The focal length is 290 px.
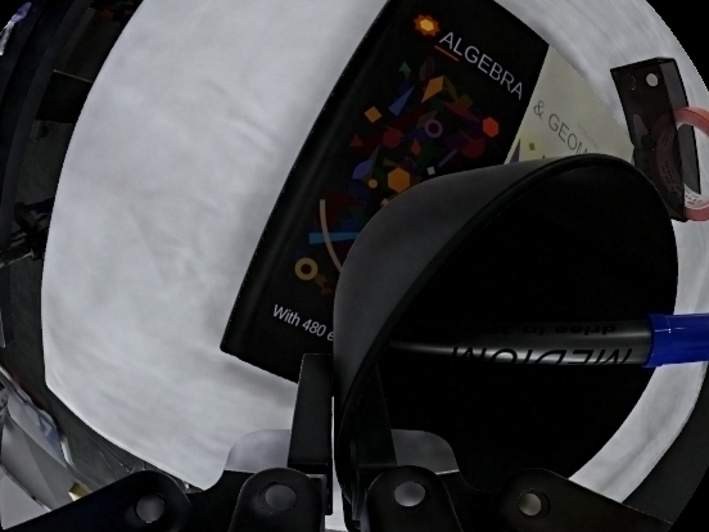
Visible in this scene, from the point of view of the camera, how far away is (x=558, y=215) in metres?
0.099

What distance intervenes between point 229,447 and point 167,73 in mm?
317

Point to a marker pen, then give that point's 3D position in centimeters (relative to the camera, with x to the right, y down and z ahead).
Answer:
(581, 342), at (7.3, 2.3, 6.9)

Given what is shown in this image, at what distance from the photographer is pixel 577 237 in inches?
3.83

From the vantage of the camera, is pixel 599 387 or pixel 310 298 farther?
pixel 310 298

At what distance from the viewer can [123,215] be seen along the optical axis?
0.150 m

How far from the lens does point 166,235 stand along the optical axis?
0.530 feet

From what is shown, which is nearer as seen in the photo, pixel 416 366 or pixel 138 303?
pixel 416 366

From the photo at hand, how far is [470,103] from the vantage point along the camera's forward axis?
132 millimetres

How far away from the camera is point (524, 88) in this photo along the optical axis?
0.130 metres

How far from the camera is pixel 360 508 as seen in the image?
41 mm

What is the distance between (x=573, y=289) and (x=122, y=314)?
29.7 centimetres

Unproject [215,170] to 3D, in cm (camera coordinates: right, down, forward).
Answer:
(-8.3, -5.9, 15.3)

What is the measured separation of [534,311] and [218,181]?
0.200 m

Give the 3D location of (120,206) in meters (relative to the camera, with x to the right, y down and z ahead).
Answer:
(-0.159, -0.043, 0.148)

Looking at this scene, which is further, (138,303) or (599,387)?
(138,303)

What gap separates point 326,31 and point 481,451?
246mm

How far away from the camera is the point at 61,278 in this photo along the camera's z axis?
159 millimetres
